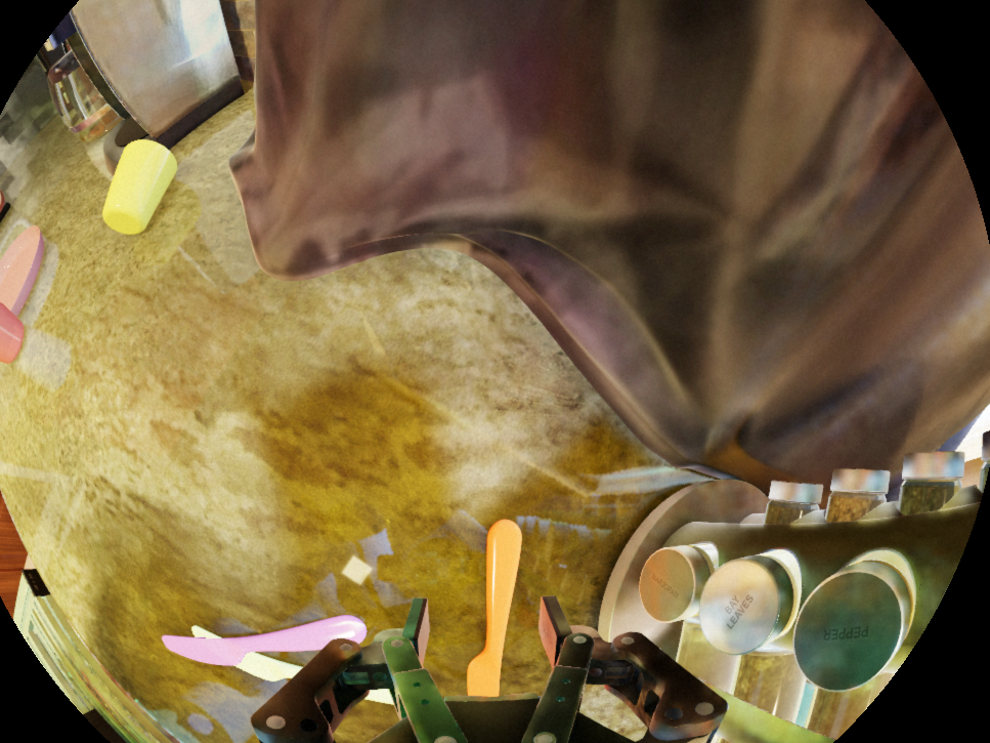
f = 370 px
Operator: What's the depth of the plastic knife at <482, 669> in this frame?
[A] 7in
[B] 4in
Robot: A
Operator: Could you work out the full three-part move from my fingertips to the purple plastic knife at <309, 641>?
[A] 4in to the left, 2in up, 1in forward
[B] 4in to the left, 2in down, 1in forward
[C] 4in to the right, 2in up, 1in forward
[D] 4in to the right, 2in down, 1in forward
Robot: B
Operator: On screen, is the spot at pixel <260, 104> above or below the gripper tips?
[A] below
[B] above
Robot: B
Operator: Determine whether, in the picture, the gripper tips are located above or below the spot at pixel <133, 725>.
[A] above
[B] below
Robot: A
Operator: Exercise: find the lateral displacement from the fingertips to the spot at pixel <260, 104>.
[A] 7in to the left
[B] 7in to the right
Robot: A
